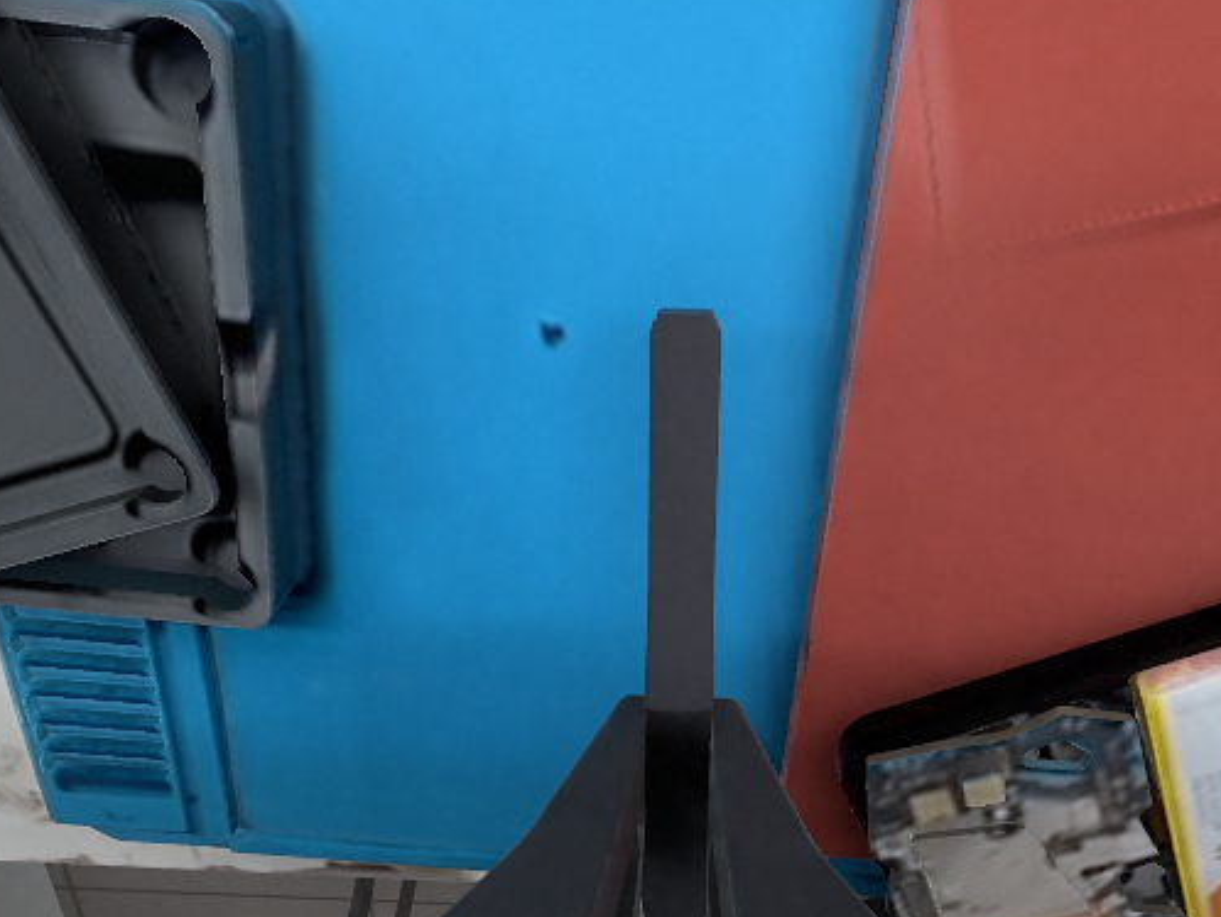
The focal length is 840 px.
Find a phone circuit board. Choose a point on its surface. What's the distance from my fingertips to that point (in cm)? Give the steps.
Where the fingertips would meet: at (679, 734), depth ≈ 10.7 cm
Phone circuit board: at (964, 849), depth ≈ 13.9 cm
Ahead = object depth − fingertip depth = 13.9 − 10.7 = 3.2 cm
Right of the fingertips ≈ 4.6 cm
Down from the fingertips ≈ 3.0 cm
Distance = √(ahead² + right² + down²) = √(3.2² + 4.6² + 3.0²) = 6.4 cm
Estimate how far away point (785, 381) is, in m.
0.124
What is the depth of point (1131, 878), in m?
0.154
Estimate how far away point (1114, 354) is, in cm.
11.5
